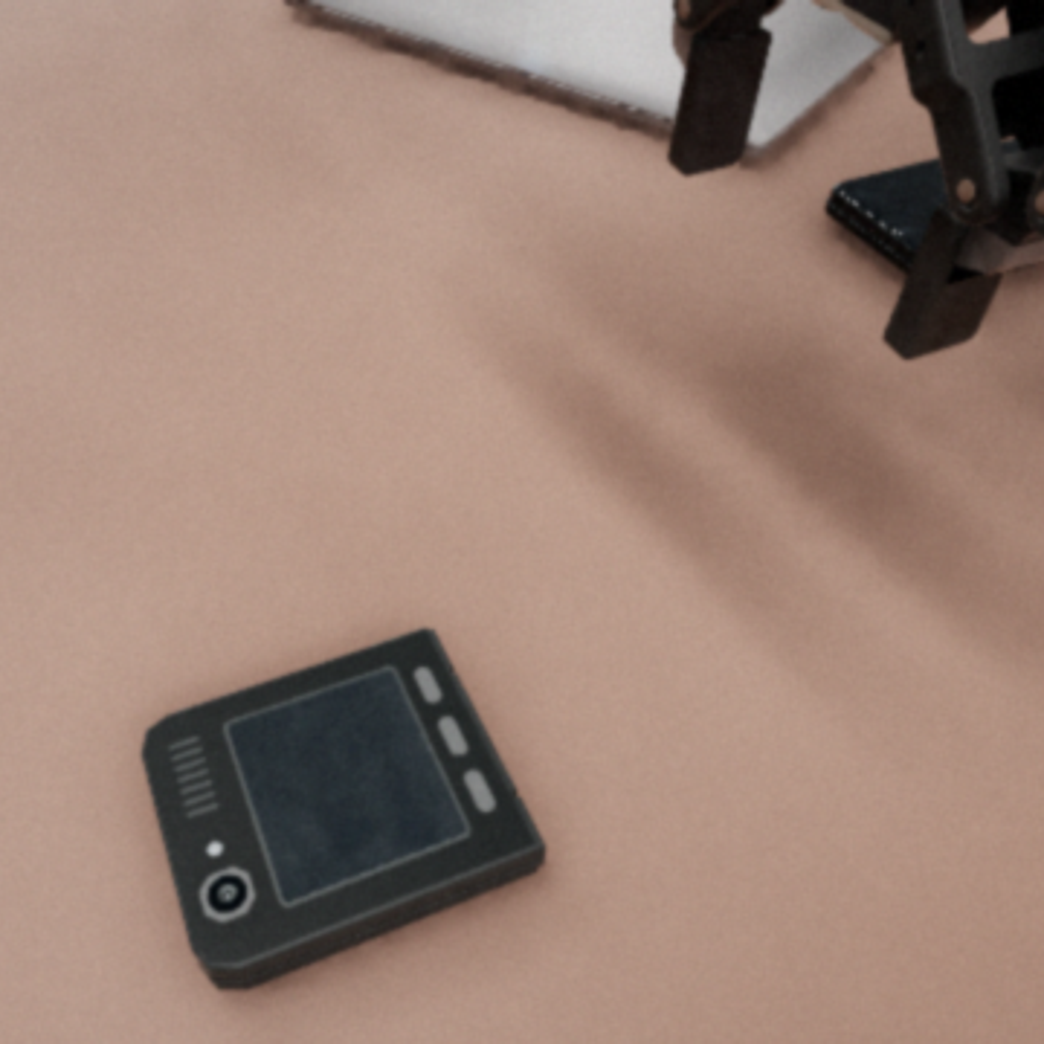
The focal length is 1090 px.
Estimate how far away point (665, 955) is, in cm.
25.5
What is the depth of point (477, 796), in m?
0.266
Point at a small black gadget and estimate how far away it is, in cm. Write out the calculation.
Location: (274, 796)
Edge pixels: (171, 867), (490, 739)
Size in the image = sqrt((490 - 171)**2 + (867 - 739)**2) = 344 px
Real size ~ 8.3 cm
Depth = focal length * real size / size in the image = 1090 * 8.3 / 344 = 26.3 cm
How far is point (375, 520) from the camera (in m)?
0.353
